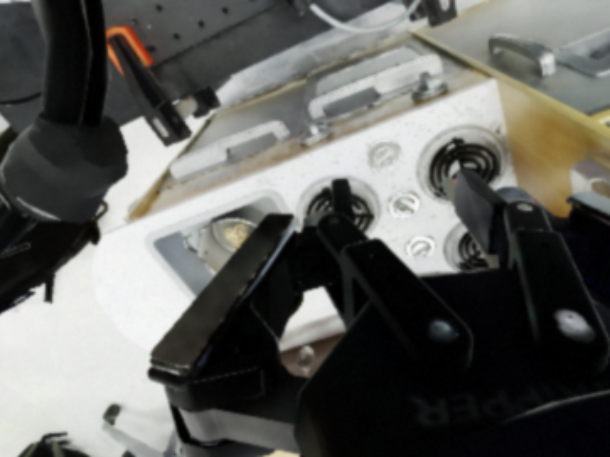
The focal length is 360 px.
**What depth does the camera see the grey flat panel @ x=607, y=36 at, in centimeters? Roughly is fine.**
I'd estimate 42 centimeters.

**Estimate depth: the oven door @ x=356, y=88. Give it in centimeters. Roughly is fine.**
Close to 58 centimeters.

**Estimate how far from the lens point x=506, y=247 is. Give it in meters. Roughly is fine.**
The camera is 0.12 meters from point x=506, y=247.

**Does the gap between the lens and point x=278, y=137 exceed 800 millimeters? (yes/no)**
no

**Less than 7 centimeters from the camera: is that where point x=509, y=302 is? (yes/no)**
no

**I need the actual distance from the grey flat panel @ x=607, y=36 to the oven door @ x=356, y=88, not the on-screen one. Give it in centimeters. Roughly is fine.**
approx 36 centimeters

